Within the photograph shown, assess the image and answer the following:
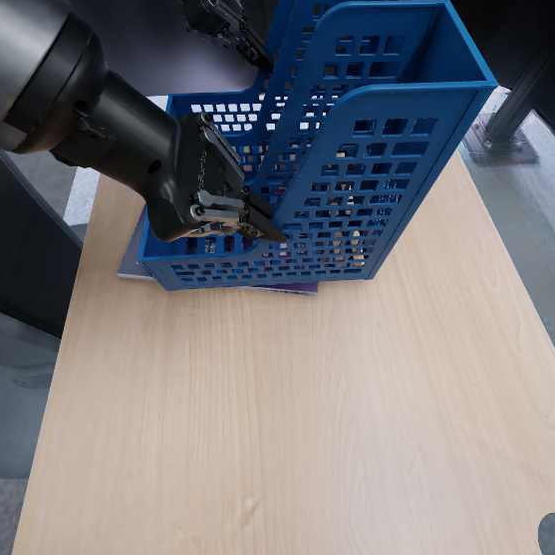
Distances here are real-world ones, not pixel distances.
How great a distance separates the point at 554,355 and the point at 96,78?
20.47 inches

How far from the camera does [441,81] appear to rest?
187 millimetres

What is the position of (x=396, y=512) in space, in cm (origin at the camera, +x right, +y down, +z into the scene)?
(11.9, 22.6, 33.6)

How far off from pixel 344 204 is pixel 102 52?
0.574 feet

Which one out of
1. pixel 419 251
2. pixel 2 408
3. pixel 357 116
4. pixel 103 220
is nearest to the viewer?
pixel 357 116

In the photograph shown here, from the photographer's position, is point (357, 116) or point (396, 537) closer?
point (357, 116)

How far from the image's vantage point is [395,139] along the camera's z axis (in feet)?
0.586

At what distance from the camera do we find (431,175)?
0.209 meters

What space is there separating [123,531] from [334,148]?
0.392 meters

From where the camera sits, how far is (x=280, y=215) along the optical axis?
0.254 meters

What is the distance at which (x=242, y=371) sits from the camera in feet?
1.276

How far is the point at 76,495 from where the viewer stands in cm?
35.5

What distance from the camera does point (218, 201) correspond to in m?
0.197

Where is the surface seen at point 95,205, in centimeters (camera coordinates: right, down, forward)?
(-26.8, -11.2, 48.0)

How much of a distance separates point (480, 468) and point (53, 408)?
459 mm

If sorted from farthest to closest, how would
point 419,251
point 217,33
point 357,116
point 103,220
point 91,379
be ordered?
point 103,220 → point 419,251 → point 91,379 → point 217,33 → point 357,116

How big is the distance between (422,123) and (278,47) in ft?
0.765

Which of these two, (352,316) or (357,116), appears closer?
(357,116)

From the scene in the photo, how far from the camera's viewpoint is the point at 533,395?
14.39 inches

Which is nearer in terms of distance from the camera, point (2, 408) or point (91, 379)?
point (91, 379)

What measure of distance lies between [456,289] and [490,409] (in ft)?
0.465

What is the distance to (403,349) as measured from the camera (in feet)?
1.279

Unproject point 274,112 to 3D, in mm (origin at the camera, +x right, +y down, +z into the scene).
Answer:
(-3, -245, 436)
